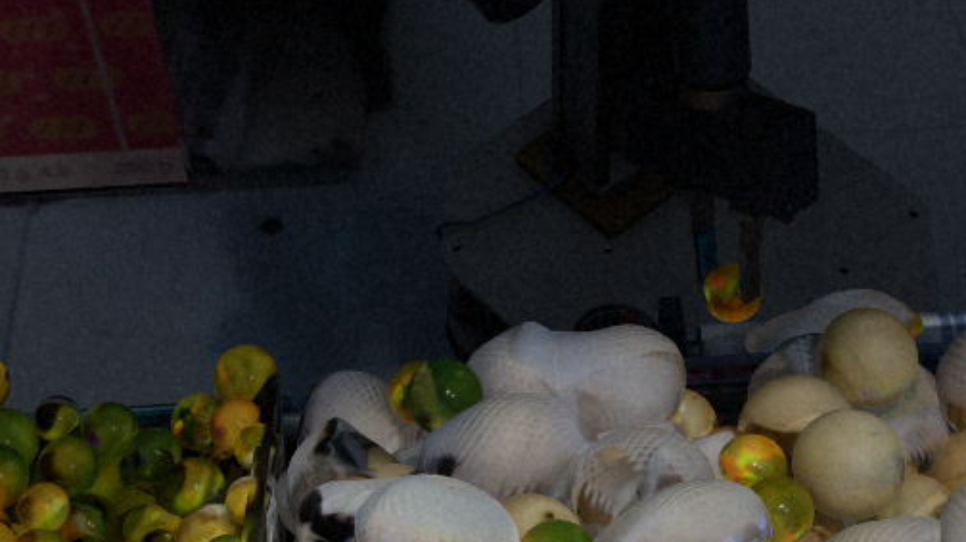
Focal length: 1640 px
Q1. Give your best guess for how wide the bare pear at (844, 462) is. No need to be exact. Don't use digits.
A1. eight centimetres

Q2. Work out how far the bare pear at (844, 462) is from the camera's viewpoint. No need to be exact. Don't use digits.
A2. one hundred nineteen centimetres

